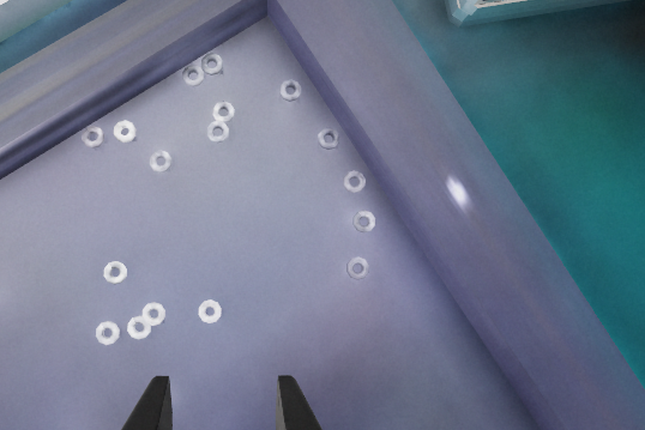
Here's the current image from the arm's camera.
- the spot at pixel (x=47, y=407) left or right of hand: Left.
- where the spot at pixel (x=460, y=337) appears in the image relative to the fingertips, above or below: Above.
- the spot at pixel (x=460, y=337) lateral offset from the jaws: Right: 2.6 in.
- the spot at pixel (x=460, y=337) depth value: 6.8 in.
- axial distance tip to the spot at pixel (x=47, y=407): 1.0 in.
